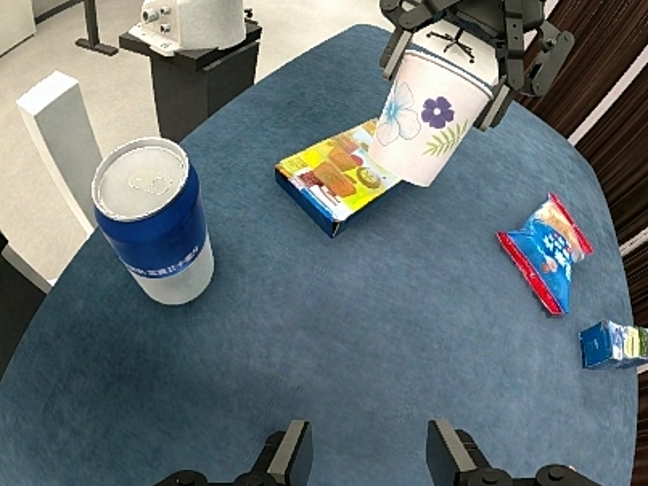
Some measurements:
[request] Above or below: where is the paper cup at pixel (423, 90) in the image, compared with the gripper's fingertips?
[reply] above
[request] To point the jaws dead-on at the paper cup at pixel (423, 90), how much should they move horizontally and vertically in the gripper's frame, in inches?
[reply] 1.4 in to the right, 6.9 in up
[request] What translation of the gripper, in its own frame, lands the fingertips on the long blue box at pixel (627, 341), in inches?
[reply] 13.8 in to the right, 1.8 in down, 7.4 in forward
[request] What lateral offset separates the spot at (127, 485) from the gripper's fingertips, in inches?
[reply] 6.5 in to the left
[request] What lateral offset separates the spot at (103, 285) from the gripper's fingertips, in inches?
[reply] 8.4 in to the left
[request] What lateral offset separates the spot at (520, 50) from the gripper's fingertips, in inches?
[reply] 4.1 in to the right
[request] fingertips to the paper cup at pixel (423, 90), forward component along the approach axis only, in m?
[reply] 0.060 m
